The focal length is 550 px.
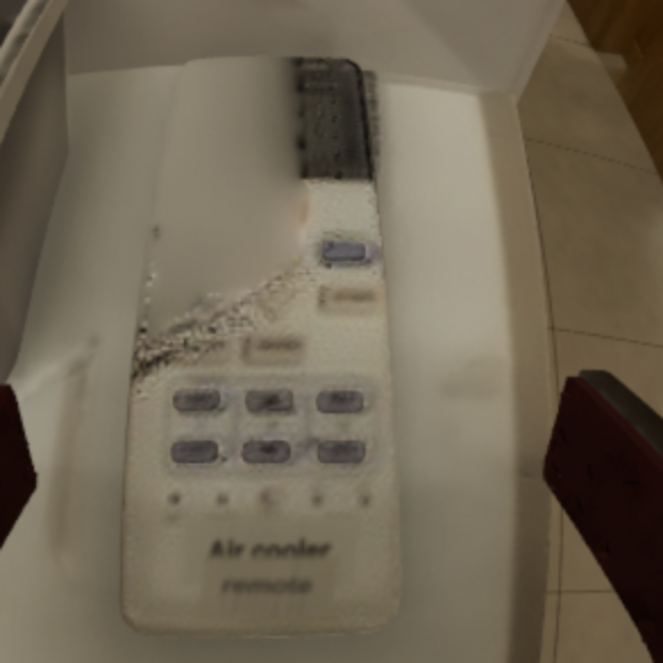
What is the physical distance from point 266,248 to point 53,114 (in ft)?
0.232

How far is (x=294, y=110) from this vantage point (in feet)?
0.455

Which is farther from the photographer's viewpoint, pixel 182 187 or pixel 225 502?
pixel 182 187

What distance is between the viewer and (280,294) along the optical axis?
117mm

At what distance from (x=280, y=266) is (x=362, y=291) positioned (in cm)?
1.8

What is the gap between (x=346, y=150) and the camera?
134 millimetres

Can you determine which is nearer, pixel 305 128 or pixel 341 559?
pixel 341 559

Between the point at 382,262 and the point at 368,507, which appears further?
the point at 382,262

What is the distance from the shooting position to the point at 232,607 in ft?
0.300

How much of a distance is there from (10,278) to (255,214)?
2.31 inches

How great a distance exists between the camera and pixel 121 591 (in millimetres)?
91

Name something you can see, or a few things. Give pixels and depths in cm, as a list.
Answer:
- white remote control [255, 353]: 11.1 cm

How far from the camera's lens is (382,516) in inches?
3.95

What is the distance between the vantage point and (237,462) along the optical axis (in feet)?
0.336

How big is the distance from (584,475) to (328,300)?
0.223 ft

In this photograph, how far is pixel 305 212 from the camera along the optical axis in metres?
0.126

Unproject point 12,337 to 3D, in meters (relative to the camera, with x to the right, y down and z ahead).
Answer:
(-0.077, -0.002, 0.119)

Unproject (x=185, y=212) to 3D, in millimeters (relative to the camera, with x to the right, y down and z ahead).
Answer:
(-33, -29, 124)
